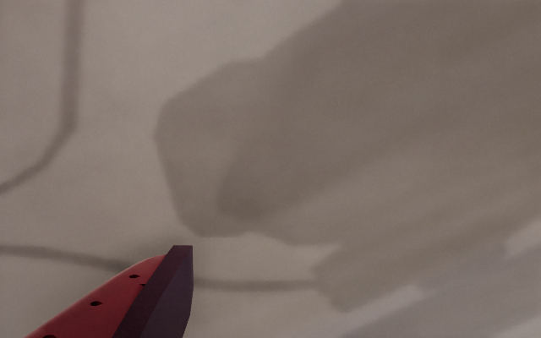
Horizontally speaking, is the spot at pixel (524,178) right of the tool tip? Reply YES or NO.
YES.
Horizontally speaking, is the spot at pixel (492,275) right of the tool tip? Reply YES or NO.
YES.
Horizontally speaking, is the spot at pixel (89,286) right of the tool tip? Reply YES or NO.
NO.
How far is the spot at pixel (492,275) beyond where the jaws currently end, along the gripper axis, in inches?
Only counting the approach direction, the spot at pixel (492,275) is forward of the fingertip plane by 1.3 in.
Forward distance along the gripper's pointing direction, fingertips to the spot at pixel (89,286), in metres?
The forward distance from the fingertips along the tool axis to the spot at pixel (89,286) is 0.013 m.
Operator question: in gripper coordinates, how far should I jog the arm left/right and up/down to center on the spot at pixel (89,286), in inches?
To line the gripper up with the spot at pixel (89,286) in its own frame, it should move 1.4 in left and 0.5 in down.
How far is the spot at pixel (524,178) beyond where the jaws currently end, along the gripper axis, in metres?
Only counting the approach direction, the spot at pixel (524,178) is forward of the fingertip plane by 0.022 m.
